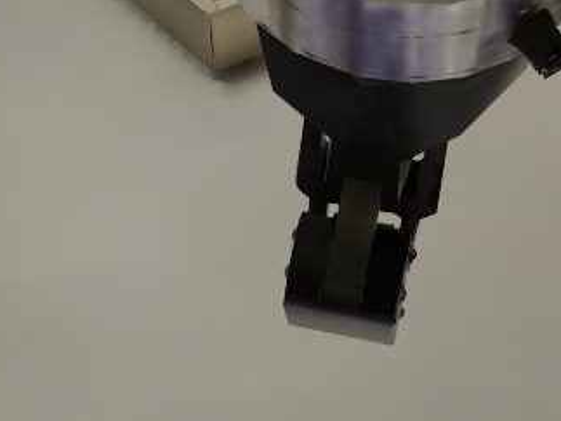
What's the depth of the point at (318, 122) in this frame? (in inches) 29 in
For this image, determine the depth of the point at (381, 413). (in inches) 41 in
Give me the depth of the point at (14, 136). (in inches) 47 in
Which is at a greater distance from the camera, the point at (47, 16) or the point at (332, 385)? the point at (47, 16)
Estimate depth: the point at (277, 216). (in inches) 45 in
